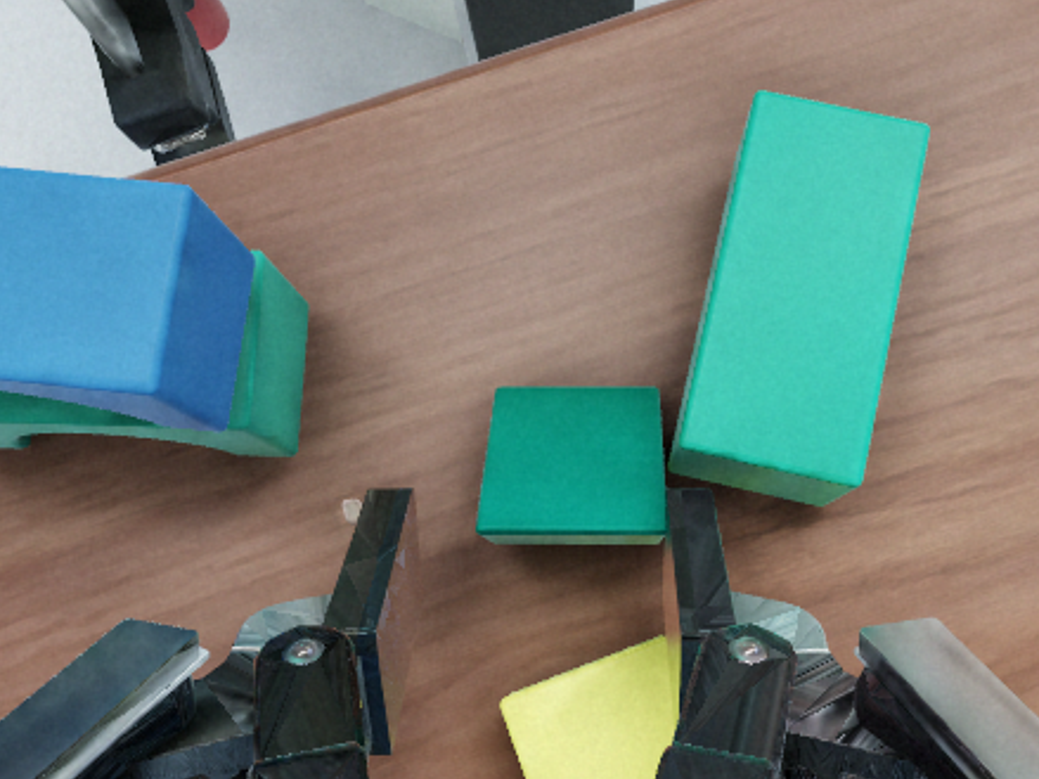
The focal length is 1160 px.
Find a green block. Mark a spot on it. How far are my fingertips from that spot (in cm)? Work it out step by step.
Where the fingertips would meet: pixel (540, 534), depth ≈ 18.6 cm
Green block: pixel (602, 436), depth ≈ 19.3 cm
Ahead = object depth - fingertip depth = 19.3 - 18.6 = 0.7 cm
Right of the fingertips ≈ 1.0 cm
Down from the fingertips ≈ -1.6 cm
Straight-line distance = sqrt(ahead^2 + right^2 + down^2) = sqrt(0.7^2 + 1.0^2 + (-1.6)^2) = 2.0 cm
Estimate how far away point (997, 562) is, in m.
0.201
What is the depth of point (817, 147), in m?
0.183
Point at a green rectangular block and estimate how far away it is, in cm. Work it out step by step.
Pixel: (817, 335)
Edges: (761, 492), (844, 106)
Size in pixels = sqrt((844 - 761)^2 + (492 - 106)^2) = 395 px
Actual size ≈ 6.3 cm
Distance = focal length * actual size / size in pixels = 1160 * 6.3 / 395 = 18.5 cm
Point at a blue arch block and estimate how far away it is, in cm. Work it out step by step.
Pixel: (173, 318)
Edges: (24, 395), (47, 170)
Size in pixels = sqrt((47 - 24)^2 + (395 - 170)^2) = 226 px
Actual size ≈ 3.0 cm
Distance = focal length * actual size / size in pixels = 1160 * 3.0 / 226 = 15.4 cm
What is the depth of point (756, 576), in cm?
20.1
